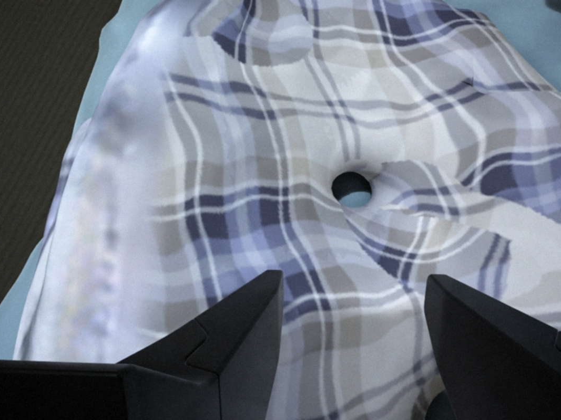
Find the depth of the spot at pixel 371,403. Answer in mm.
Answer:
143 mm
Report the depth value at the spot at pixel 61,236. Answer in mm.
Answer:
124 mm
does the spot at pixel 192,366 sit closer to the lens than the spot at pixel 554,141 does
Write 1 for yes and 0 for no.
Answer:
1
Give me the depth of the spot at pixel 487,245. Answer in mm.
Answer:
148 mm
